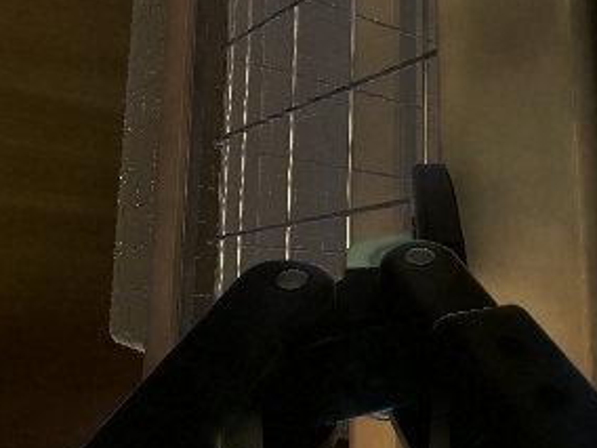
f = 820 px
Please report the distance between the lens and the surface at 474,7.
A: 5 centimetres
B: 16 centimetres
C: 2 centimetres
D: 9 centimetres
=> B
Of the surface at 47,276 and the surface at 492,125, which has the smaller depth?
A: the surface at 47,276
B: the surface at 492,125
=> B
Which of the surface at 156,310 and the surface at 566,118 is at the front, depth-wise?
A: the surface at 566,118
B: the surface at 156,310
=> A
Is the gap between the camera and the surface at 513,207 smaller than 30 centimetres?
A: Yes
B: No
=> A
What's the distance to the surface at 463,28 from the camera position?
A: 16 centimetres
B: 11 centimetres
=> A
distance from the surface at 156,310 to the surface at 463,28?
A: 24 centimetres
B: 47 centimetres
=> B
Judging from the image, how far is the surface at 47,276 from the surface at 513,207?
A: 162 centimetres
B: 93 centimetres
=> B
